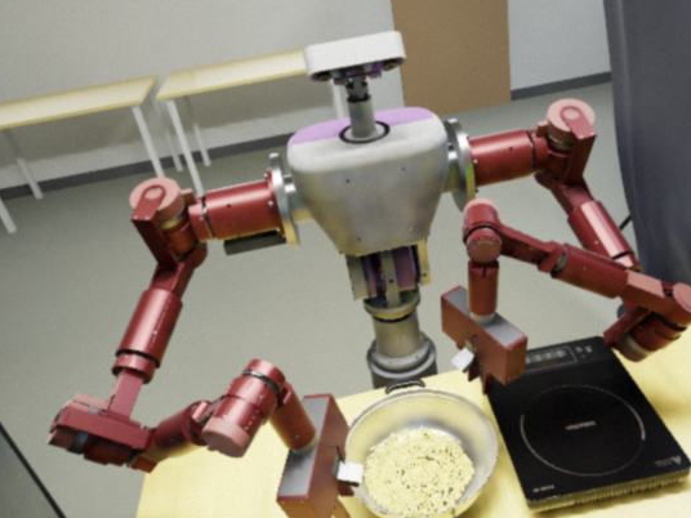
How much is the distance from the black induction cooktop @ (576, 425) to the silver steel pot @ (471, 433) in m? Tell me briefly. Around 0.190 metres, point to point.
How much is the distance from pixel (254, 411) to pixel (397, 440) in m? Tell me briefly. Around 0.527 metres, point to point.
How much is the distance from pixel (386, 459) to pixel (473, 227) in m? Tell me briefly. Around 0.497 metres, point to point.
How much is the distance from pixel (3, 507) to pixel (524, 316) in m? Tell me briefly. Around 1.943 metres, point to point.
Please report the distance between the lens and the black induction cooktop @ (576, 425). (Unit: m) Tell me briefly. Somewhere near 1.019 metres.
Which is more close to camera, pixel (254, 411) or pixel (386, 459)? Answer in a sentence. Pretty sure it's pixel (254, 411).
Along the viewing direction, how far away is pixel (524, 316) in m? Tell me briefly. Close to 2.511 metres.
